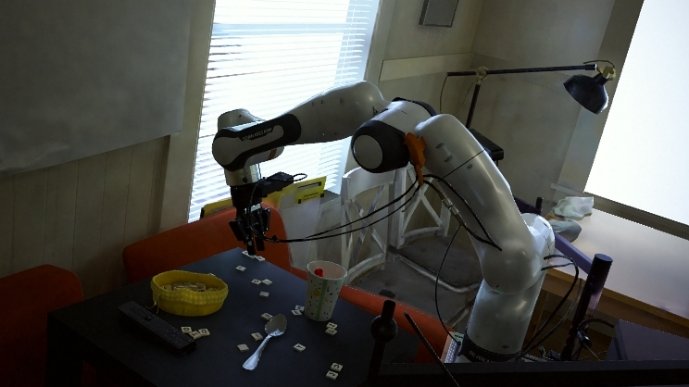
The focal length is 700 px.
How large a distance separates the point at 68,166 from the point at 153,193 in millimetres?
317

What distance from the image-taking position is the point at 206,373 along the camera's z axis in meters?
1.264

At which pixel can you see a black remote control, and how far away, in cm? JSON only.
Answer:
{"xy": [135, 312], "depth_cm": 136.1}

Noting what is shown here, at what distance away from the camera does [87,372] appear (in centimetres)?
160.6

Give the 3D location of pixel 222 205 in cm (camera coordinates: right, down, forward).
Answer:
(-36.9, 3.8, 211.2)

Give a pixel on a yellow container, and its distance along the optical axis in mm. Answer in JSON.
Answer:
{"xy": [192, 300], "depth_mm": 1423}

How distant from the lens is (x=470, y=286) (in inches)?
113.47

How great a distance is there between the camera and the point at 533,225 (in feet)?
4.267

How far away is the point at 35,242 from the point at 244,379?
645 millimetres

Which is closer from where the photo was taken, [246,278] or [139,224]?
[246,278]

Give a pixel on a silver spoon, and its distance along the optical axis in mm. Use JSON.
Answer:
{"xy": [274, 325], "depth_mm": 1452}

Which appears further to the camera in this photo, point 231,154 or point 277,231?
point 277,231

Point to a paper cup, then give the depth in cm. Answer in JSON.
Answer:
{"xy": [327, 296], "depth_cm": 149.3}

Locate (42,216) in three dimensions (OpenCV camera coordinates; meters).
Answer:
(-0.682, 0.051, 1.573)

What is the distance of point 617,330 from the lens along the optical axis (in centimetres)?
152.8

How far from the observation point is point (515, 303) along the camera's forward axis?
1.317 m

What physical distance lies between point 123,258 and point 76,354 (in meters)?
0.491

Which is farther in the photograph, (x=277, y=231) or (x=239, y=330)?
(x=277, y=231)

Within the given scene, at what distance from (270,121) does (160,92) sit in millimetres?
409

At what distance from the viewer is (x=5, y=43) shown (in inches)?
52.40

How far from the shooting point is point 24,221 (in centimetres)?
153.5
